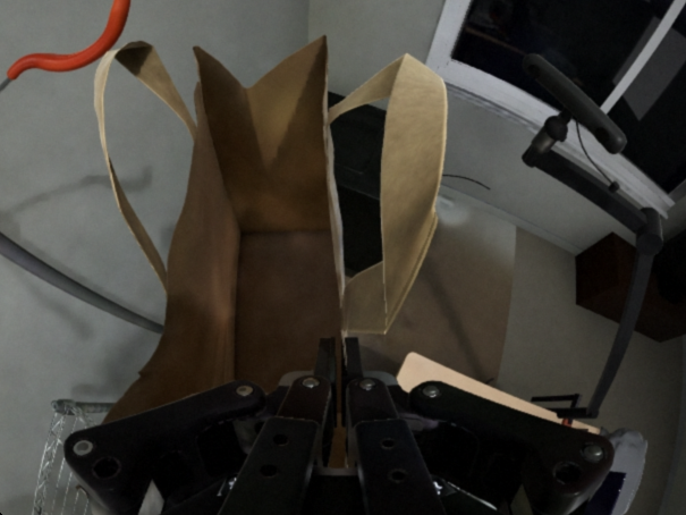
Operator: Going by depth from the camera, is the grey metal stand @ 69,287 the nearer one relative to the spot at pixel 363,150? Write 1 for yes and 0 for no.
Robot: 1
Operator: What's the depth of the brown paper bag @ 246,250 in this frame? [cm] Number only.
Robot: 48.2
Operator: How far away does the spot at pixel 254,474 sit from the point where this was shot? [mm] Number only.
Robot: 41
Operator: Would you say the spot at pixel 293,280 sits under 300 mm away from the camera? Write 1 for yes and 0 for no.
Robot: 0
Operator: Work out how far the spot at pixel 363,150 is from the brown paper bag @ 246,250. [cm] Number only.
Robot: 73.7
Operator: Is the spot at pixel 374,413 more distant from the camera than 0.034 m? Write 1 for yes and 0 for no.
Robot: 1
